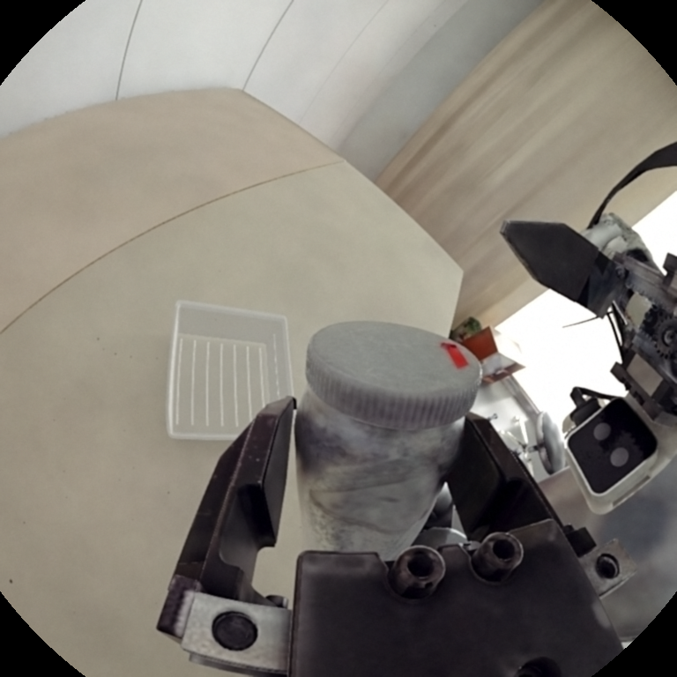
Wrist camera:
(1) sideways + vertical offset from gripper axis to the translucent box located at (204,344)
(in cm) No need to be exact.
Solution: 13 left; 3 down
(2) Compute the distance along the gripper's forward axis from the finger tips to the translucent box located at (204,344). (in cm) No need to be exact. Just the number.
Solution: 14
